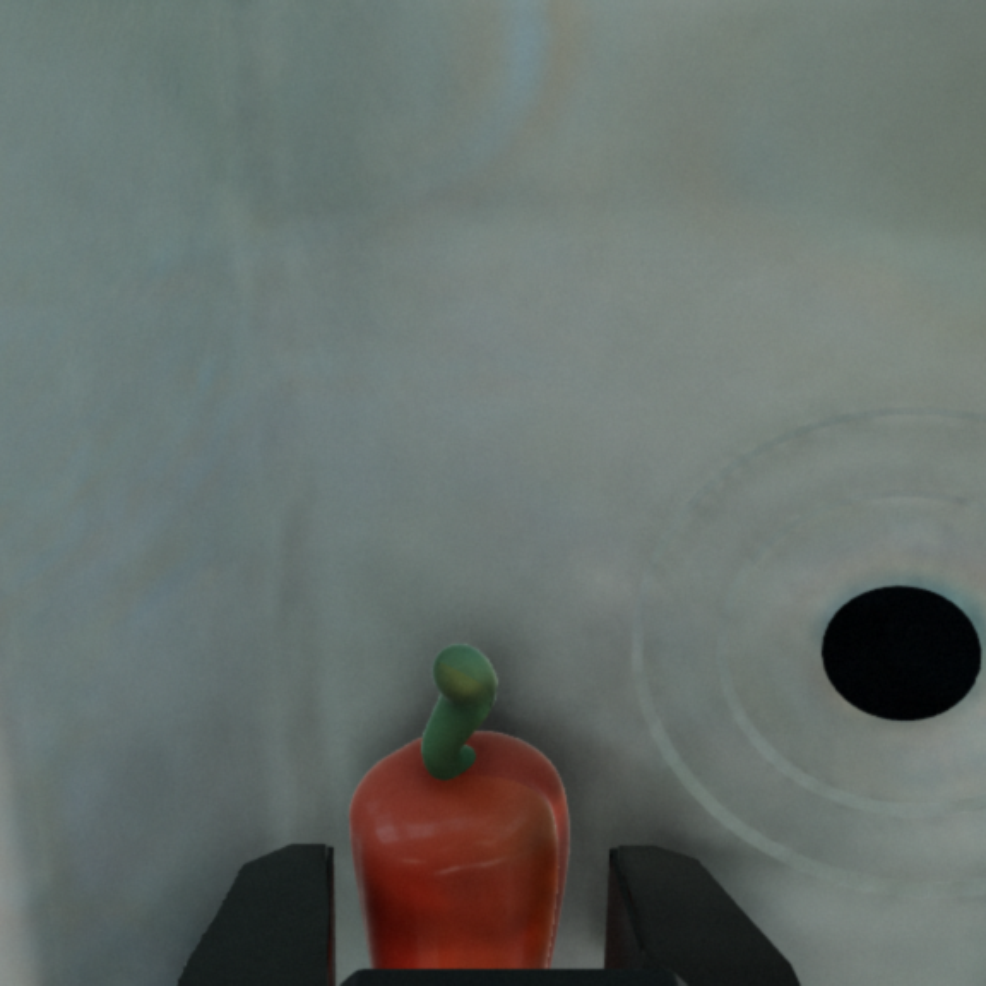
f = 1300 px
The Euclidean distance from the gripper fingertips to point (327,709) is 3.4 cm.
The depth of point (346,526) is 17.5 cm.
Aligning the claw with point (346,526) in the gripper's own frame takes 1.6 cm left and 4.7 cm up.
